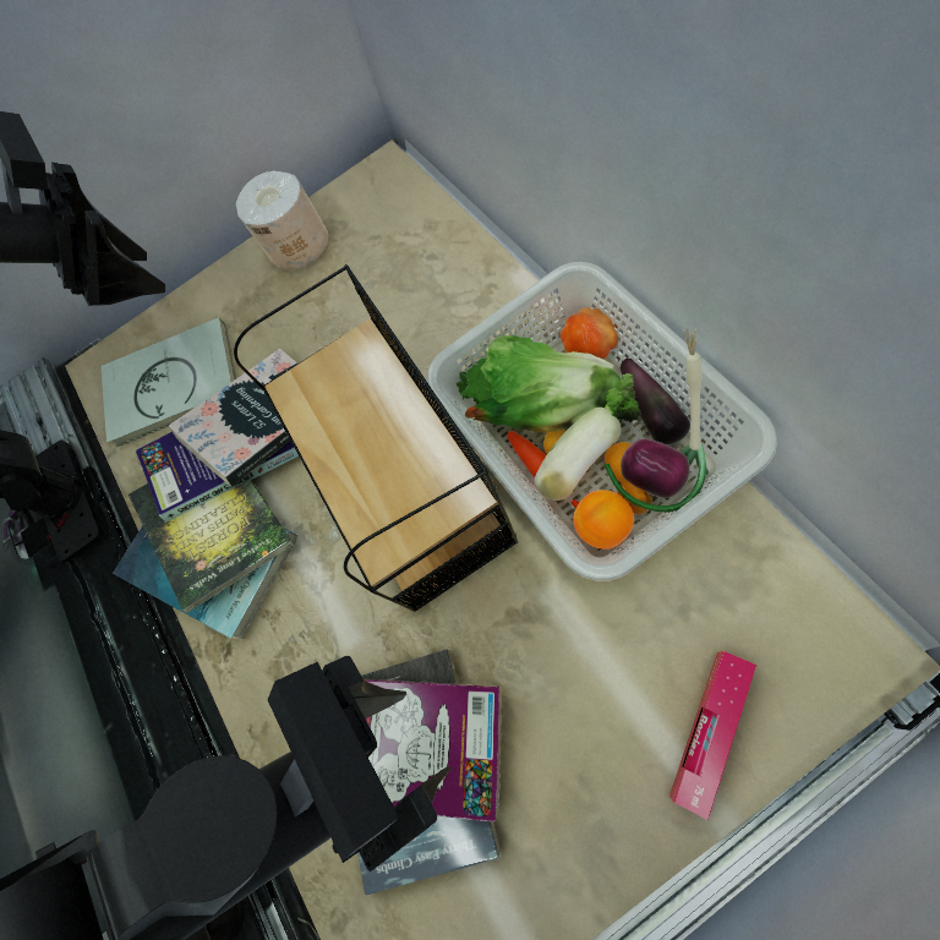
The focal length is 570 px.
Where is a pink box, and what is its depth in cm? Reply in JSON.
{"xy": [700, 769], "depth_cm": 57.4}
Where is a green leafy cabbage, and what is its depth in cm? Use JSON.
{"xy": [559, 393], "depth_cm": 67.8}
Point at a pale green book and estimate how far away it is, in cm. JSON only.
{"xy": [147, 380], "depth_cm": 90.9}
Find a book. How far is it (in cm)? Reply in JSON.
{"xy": [219, 541], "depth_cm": 74.7}
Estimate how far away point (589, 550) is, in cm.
69.8
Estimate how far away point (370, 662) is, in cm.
70.6
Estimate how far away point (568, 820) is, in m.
0.608
